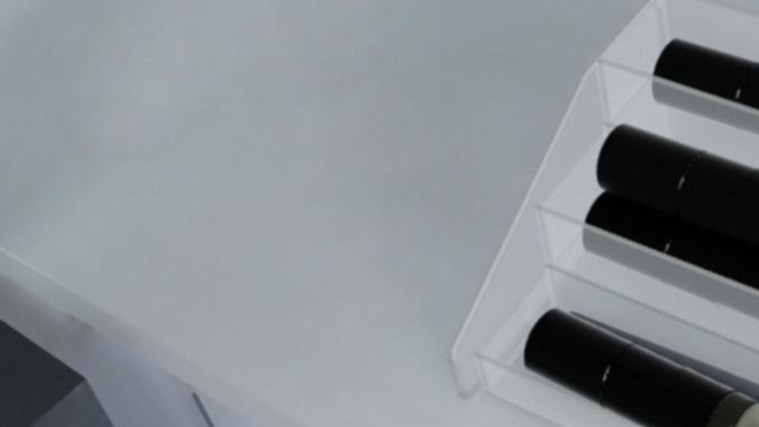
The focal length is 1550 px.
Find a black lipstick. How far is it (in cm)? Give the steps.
Pixel: (705, 201)
Edge pixels: (663, 212), (687, 143)
Size in pixels = √((687 - 663)² + (212 - 143)²) = 73 px
Real size ≈ 1.8 cm
Distance from the camera = focal length × real size / size in pixels = 1550 × 1.8 / 73 = 38.2 cm
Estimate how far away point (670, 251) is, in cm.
39.3
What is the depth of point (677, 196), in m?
0.388
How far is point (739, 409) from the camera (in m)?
0.373
